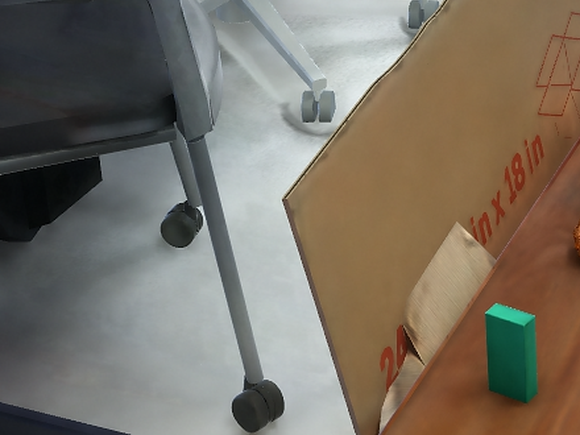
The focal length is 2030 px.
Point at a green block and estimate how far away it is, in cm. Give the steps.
Position in the image: (505, 351)
Edge pixels: (486, 354), (536, 352)
Span in pixels = sqrt((536 - 486)^2 + (354 - 352)^2) = 50 px
Actual span ≈ 3.2 cm
Depth = focal length * actual span / span in pixels = 2030 * 3.2 / 50 = 129.9 cm
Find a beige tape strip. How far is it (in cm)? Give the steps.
Position in the image: (451, 277)
Edge pixels: (403, 316), (441, 342)
Span in pixels = sqrt((441 - 403)^2 + (342 - 316)^2) = 46 px
Actual span ≈ 3.2 cm
Depth = focal length * actual span / span in pixels = 2030 * 3.2 / 46 = 141.2 cm
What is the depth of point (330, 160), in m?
1.261
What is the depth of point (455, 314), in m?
1.380
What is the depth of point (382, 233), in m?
1.323
